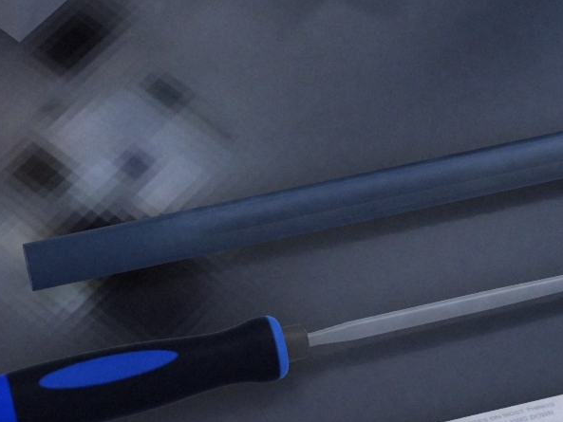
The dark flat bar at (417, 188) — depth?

From the viewpoint of this photo, the dark flat bar at (417, 188) is 65.1 cm away.

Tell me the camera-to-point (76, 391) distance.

The camera sees point (76, 391) at a depth of 60.6 cm.

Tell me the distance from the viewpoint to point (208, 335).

The depth of point (208, 335) is 62.0 cm.

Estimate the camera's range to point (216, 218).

Point (216, 218) lies at roughly 64.2 cm from the camera.

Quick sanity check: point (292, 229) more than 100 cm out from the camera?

no

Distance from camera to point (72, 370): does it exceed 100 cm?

no

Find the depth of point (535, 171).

Along the camera's viewing axis, point (535, 171) is 65.8 cm out.

